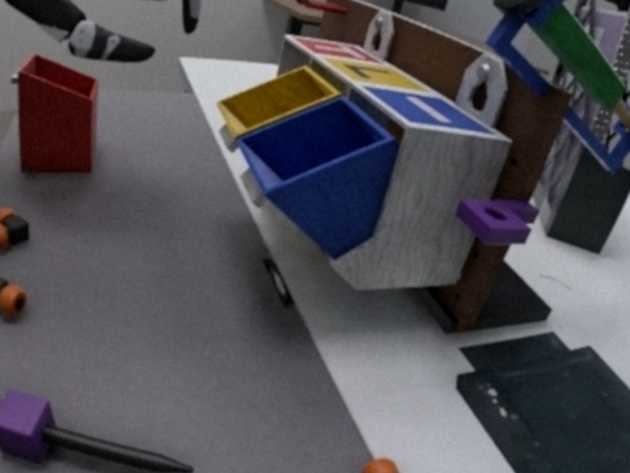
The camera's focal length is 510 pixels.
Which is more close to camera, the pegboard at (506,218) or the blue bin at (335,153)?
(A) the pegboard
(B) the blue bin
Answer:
A
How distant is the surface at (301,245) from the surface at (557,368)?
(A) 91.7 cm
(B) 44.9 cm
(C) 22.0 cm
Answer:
C
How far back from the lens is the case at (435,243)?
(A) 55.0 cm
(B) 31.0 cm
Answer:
B
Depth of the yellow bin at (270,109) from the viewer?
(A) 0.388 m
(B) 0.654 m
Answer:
A
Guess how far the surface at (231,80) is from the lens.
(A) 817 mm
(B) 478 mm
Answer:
A
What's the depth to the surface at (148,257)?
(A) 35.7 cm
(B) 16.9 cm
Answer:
A
